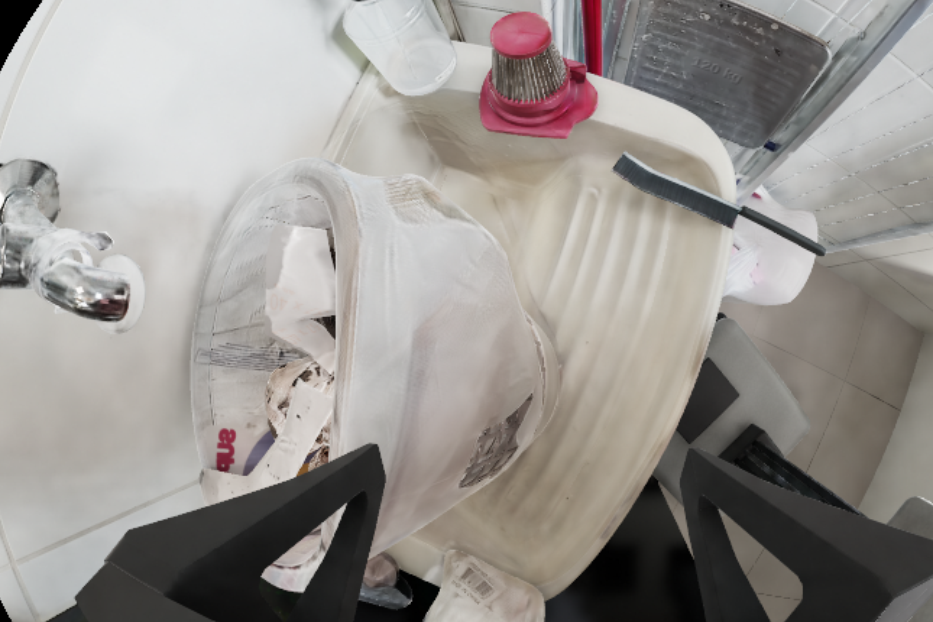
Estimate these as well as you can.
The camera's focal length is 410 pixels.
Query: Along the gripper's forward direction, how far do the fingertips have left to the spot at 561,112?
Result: Around 0.296 meters
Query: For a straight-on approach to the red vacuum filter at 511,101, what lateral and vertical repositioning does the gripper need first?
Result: Left by 0.021 meters / up by 0.146 meters
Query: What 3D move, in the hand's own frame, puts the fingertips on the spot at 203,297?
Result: Left by 0.273 meters / up by 0.007 meters / forward by 0.159 meters
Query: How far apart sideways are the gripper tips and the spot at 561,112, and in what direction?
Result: Right by 0.024 meters
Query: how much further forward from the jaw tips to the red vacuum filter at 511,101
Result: Around 0.279 meters
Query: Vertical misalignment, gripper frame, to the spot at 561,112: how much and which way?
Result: Up by 0.140 meters
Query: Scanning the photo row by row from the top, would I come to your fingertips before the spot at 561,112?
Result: No
